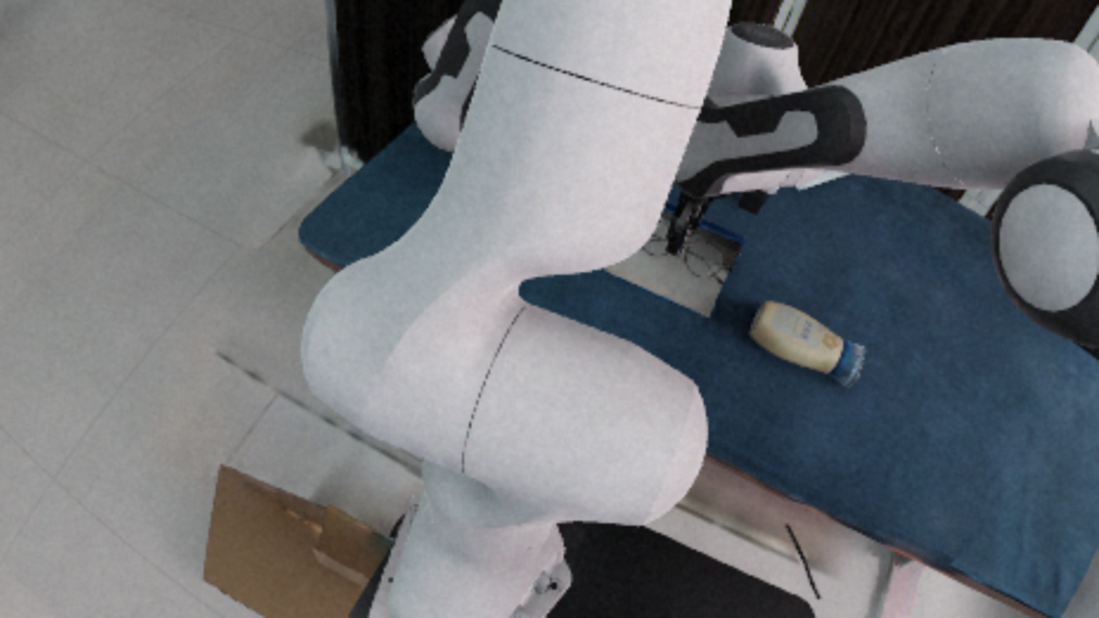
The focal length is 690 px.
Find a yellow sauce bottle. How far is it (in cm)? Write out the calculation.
Location: (780, 323)
Edges: (755, 317), (838, 358)
Apparent span = sqrt((838 - 755)^2 + (358 - 317)^2) = 93 px
Real span ≈ 12.2 cm
Distance = focal length * real span / apparent span = 690 * 12.2 / 93 = 90.5 cm
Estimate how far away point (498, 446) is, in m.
0.359
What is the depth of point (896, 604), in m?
1.485
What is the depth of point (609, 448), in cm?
35.7
